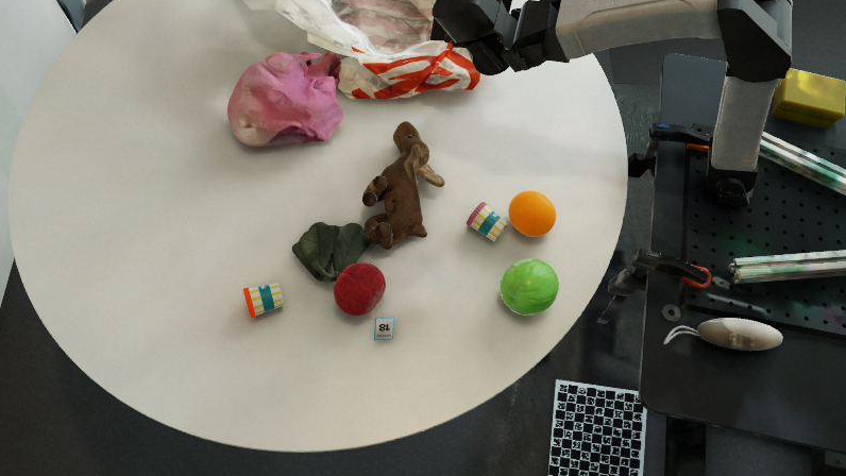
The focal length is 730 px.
Can you estimate how far the red plush toy at (358,278) is from the orange at (523,214), in m?
0.260 metres
How wide is the orange at (523,214), so I know how far to open the claw, in m?
0.072 metres
Could a parallel gripper set to 0.4 metres close around the pink bag at (281,89)? Reply YES or NO.
YES
Would a 0.2 metres slot accommodate the green fruit at (527,288) widthwise? Reply YES or NO.
YES
Tell me which of the chequered board at (593,466) and the green fruit at (527,288) sits nearer to the lens.
the green fruit
